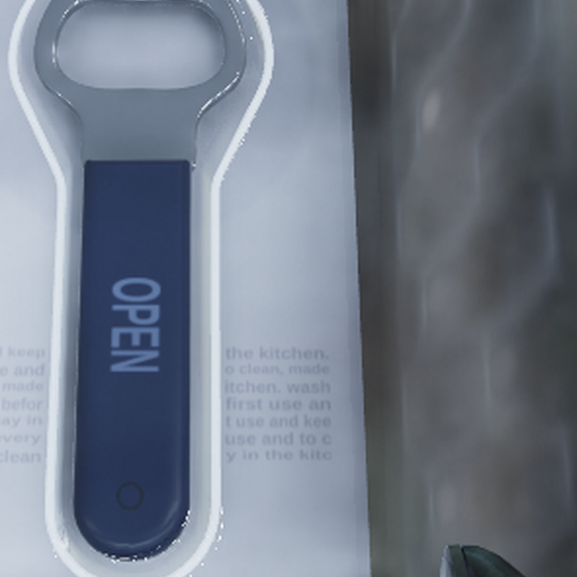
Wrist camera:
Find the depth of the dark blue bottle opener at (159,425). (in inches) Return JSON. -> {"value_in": 6.6}
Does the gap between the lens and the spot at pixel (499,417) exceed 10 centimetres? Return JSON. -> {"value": true}
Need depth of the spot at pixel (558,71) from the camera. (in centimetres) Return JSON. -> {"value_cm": 14.2}
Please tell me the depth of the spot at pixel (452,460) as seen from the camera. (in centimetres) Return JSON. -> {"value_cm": 15.6}
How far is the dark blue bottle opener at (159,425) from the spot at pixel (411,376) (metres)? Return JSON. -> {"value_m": 0.039}
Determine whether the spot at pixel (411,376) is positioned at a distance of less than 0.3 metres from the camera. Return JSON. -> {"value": true}
